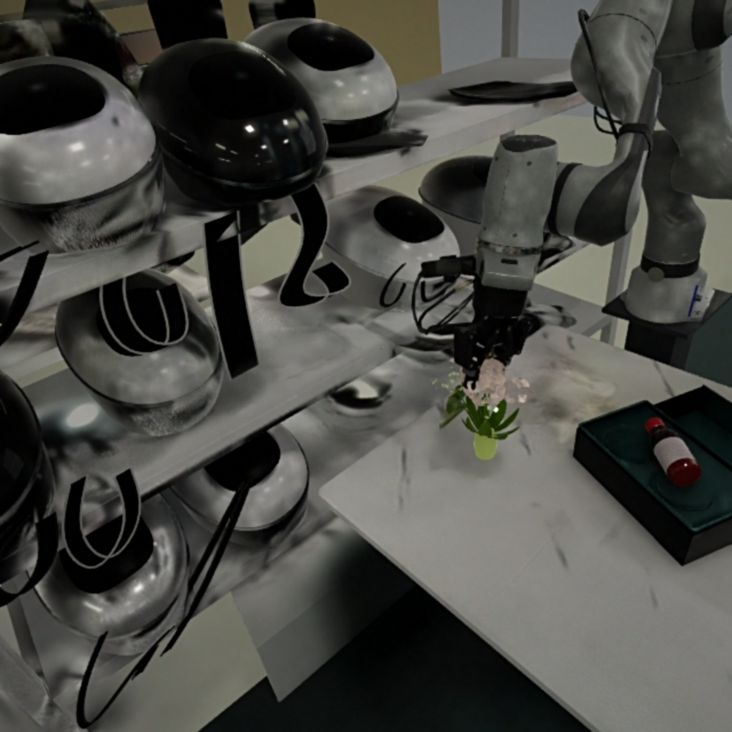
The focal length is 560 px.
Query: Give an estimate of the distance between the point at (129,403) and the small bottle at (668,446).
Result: 987 millimeters.
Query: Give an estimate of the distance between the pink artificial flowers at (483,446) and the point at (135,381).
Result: 692 millimeters.
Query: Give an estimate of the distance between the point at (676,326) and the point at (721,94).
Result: 472 millimeters.
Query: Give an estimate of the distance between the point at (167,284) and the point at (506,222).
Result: 850 millimeters.
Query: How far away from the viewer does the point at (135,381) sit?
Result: 1127 millimeters.
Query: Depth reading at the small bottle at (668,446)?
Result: 829 millimeters.
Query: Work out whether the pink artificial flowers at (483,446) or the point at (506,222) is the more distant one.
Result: The pink artificial flowers at (483,446).
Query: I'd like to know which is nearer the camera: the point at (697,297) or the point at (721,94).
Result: The point at (721,94).
